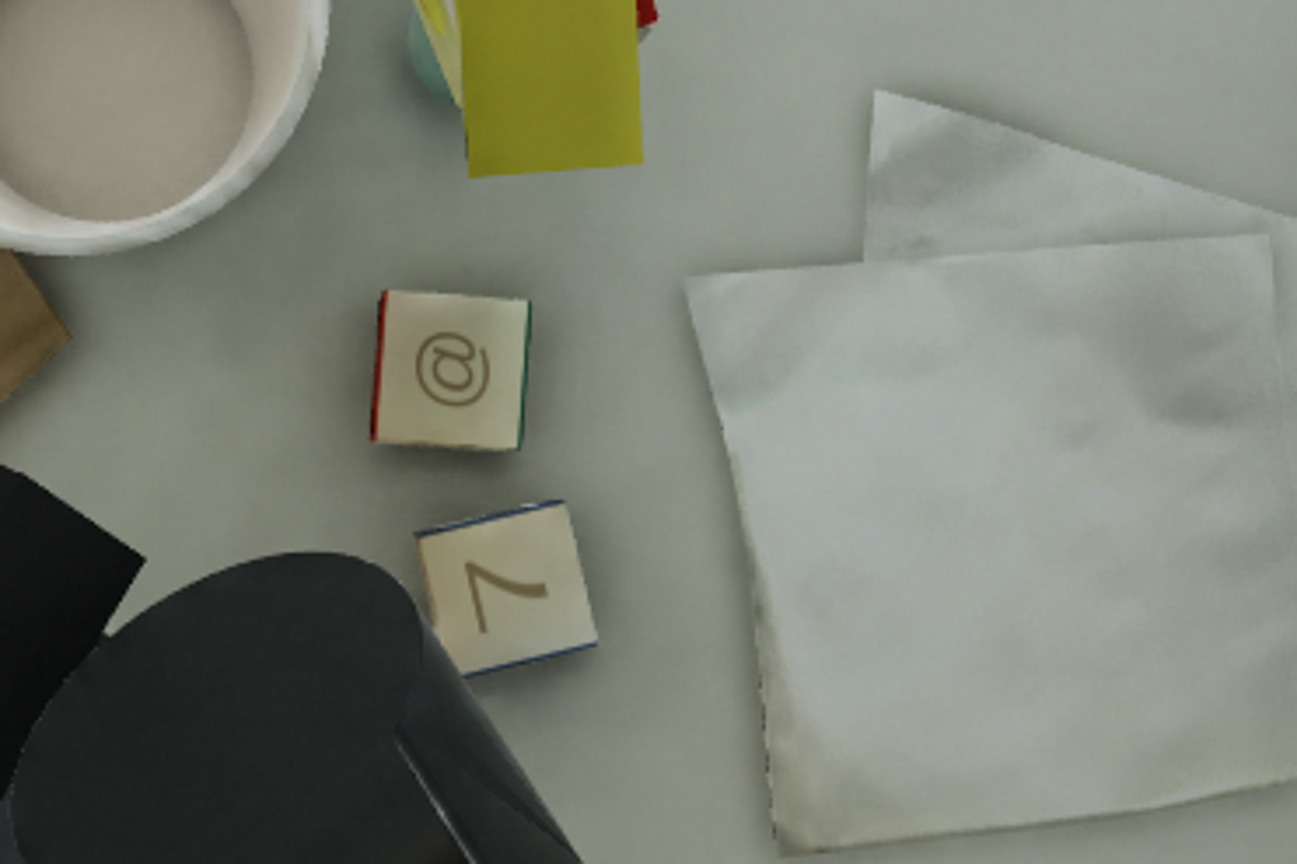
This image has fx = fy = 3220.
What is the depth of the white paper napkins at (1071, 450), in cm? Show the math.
Physical size ≈ 14.5 cm
Edges: (1035, 136), (1113, 818)
Size in the image = √((1113 − 1035)² + (818 − 136)²) = 686 px
Depth = focal length × physical size ÷ size in the image = 3220 × 14.5 ÷ 686 = 68.1 cm
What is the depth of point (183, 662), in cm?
41.0
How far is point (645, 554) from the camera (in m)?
0.674
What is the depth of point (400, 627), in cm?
39.8
